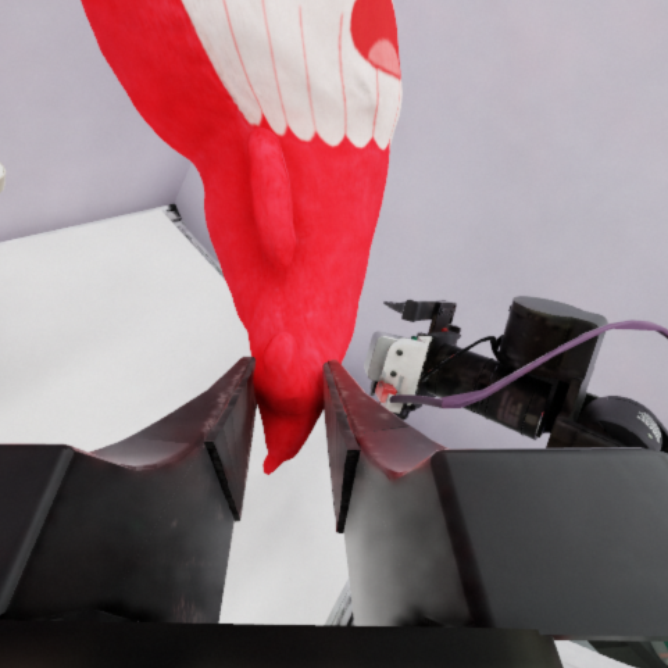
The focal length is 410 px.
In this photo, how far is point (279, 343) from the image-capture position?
11.4 cm

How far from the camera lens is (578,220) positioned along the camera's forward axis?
55.8 cm

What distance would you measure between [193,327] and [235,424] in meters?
0.636

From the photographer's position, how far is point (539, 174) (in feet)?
1.815

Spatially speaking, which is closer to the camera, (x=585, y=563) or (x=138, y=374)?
(x=585, y=563)

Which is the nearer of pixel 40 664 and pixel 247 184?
pixel 40 664

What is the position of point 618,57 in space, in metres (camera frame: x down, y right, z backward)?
(-0.313, 0.315, -0.470)

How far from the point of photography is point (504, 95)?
1.736 feet

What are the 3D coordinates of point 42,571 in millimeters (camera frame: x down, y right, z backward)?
(19, -23, -33)

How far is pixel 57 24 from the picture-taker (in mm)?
406

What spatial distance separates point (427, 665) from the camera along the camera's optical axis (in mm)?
29

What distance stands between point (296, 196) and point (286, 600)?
0.571m

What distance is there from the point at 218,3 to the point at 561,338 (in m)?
0.353

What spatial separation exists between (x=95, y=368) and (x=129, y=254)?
0.241m

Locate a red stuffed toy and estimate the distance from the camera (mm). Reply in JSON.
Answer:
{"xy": [297, 63], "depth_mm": 115}

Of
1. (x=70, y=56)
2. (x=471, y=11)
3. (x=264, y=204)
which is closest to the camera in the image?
(x=264, y=204)

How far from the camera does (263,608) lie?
535mm

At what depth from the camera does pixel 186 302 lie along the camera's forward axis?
2.366 feet
